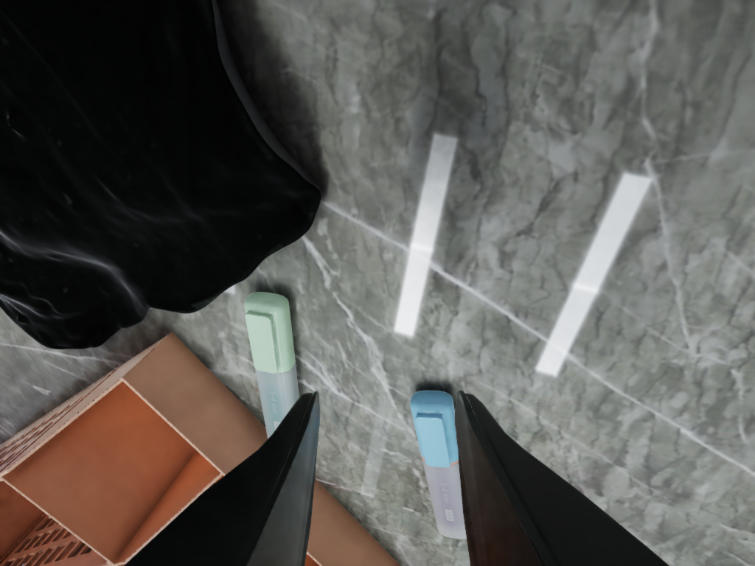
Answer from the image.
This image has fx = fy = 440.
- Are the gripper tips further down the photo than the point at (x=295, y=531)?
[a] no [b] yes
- [a]
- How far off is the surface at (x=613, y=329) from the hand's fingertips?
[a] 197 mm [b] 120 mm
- [b]
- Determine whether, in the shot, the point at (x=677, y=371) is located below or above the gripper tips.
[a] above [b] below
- [a]
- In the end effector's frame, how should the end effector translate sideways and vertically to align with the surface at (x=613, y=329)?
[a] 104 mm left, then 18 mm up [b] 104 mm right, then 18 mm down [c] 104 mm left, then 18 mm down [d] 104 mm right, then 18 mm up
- [d]
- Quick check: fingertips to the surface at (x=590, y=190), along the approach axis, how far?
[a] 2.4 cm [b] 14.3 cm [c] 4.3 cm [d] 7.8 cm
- [c]
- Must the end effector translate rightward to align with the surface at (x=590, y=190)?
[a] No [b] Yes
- [b]
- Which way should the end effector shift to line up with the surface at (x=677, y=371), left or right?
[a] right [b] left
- [a]
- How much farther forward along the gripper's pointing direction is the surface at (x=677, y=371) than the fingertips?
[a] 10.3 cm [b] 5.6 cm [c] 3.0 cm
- [b]
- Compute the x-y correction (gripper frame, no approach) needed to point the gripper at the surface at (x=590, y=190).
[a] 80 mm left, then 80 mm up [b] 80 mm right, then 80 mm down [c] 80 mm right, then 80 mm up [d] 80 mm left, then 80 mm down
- [c]
